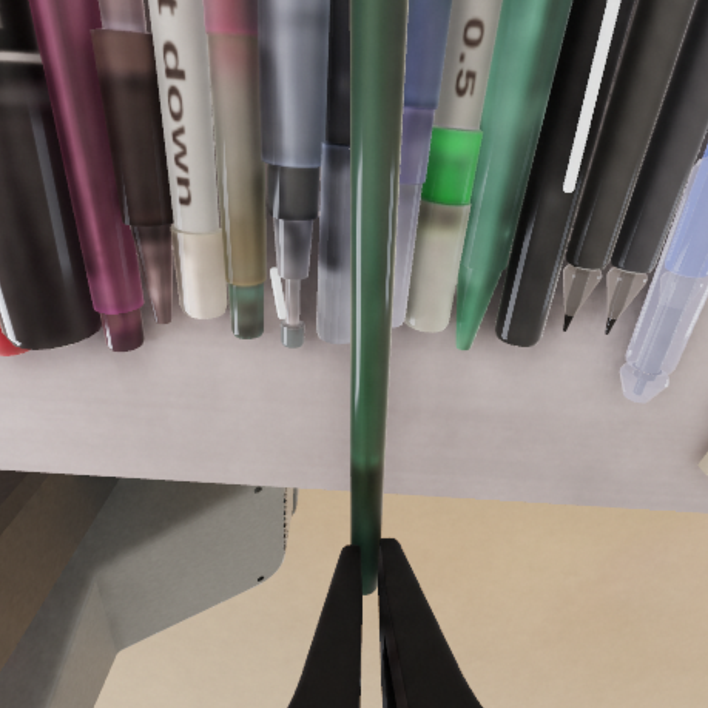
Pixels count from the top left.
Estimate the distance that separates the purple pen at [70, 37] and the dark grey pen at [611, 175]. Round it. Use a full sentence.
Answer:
The distance separating the purple pen at [70, 37] and the dark grey pen at [611, 175] is roughly 10 centimetres.
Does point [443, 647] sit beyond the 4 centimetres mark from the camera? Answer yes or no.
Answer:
yes
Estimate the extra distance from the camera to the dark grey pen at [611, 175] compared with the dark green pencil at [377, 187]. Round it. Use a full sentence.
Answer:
The distance from the camera to the dark grey pen at [611, 175] exceeds that to the dark green pencil at [377, 187] by 3 centimetres.
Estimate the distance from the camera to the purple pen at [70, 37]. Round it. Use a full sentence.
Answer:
Looking through the camera, the purple pen at [70, 37] is about 8 centimetres away.
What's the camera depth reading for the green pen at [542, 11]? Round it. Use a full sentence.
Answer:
In camera coordinates, the green pen at [542, 11] has a depth of 7 centimetres.
